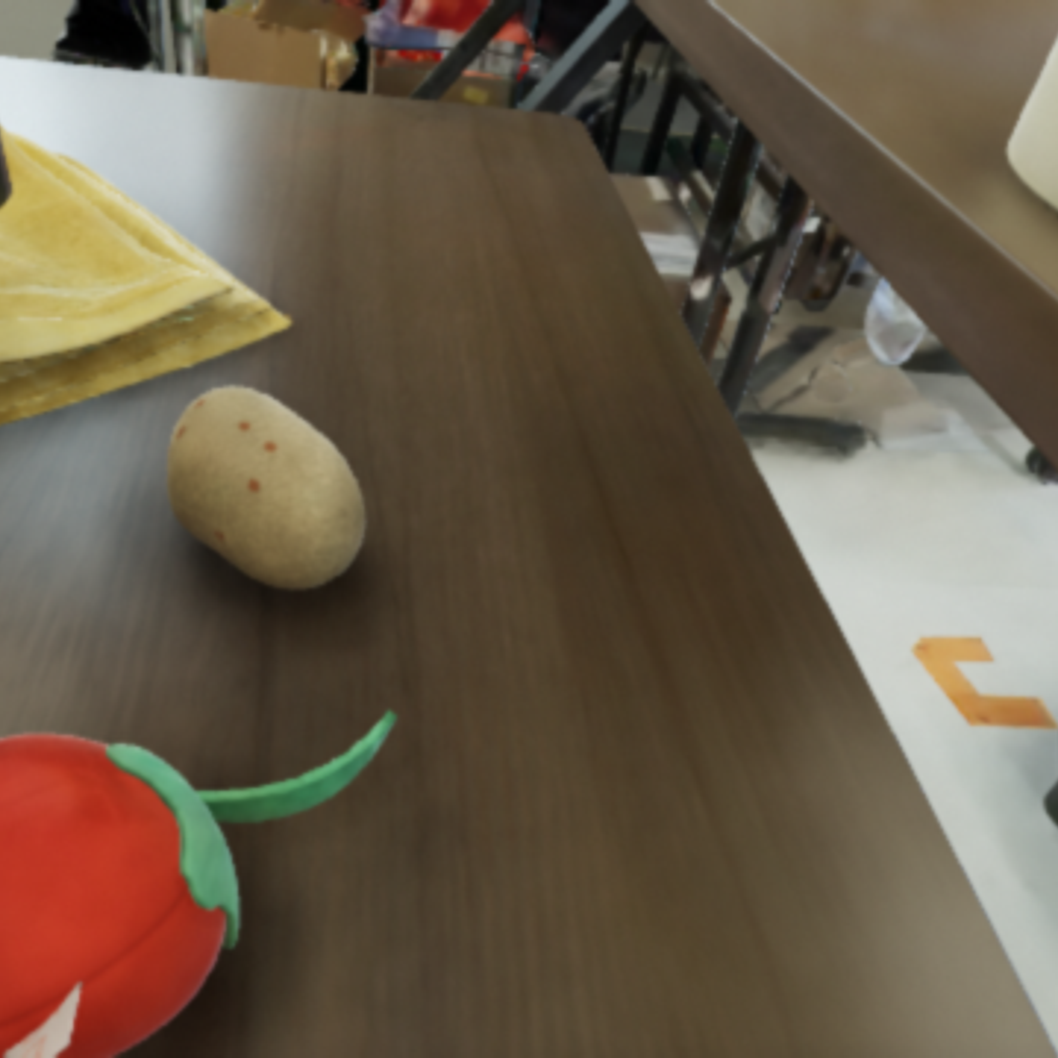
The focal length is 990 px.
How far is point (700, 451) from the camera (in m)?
0.323
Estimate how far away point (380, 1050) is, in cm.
16.7
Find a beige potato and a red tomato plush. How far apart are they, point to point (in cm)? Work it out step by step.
Beige potato: pixel (257, 504), depth ≈ 23.3 cm
Red tomato plush: pixel (130, 859), depth ≈ 14.1 cm
Offset in the image plane ≈ 5.3 cm
Depth offset = 23.3 − 14.1 = 9.2 cm
Straight-line distance = √(offset in the image plane² + depth offset²) = √(5.3² + 9.2²) = 10.6 cm
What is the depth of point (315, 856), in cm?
19.4
